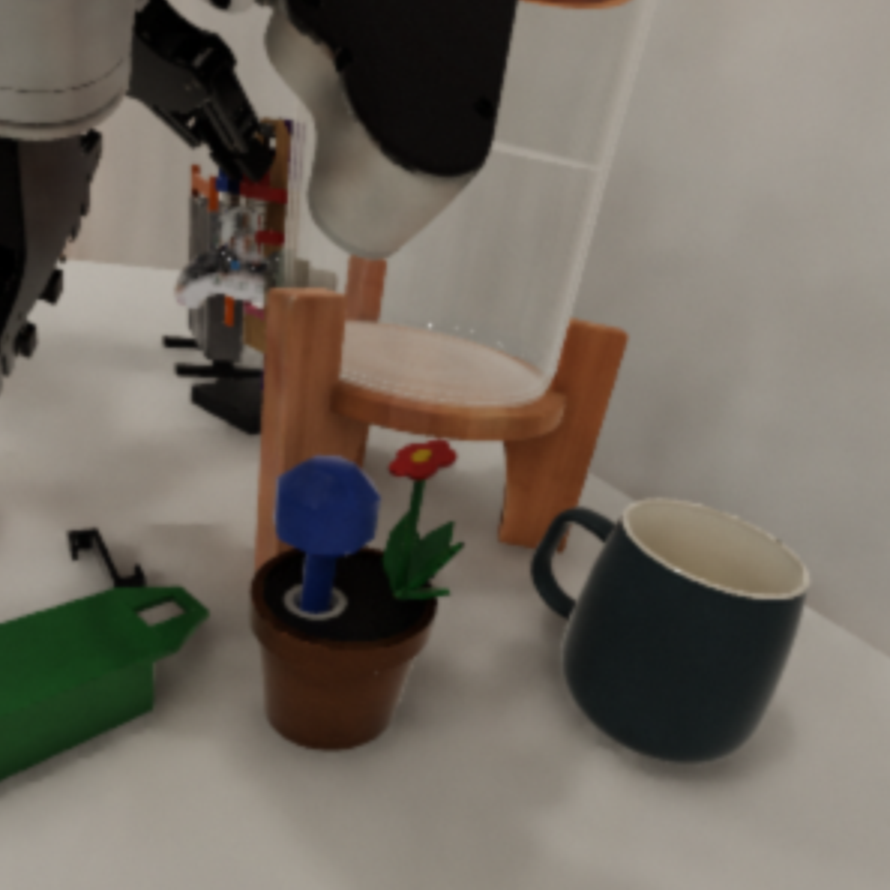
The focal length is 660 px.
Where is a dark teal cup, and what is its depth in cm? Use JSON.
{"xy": [651, 672], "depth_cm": 25.1}
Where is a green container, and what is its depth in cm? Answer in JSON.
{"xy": [43, 669], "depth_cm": 21.5}
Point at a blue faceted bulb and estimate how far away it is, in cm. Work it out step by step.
Position in the image: (316, 507)
Edges: (275, 534), (374, 534)
Span in the image = 374 - 275 = 99 px
True span ≈ 3.1 cm
Depth = focal length * true span / span in the image = 660 * 3.1 / 99 = 20.7 cm
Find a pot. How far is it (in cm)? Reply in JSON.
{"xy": [373, 633], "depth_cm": 23.0}
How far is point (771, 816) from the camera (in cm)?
26.3
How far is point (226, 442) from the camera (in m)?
0.457
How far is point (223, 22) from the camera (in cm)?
101.6
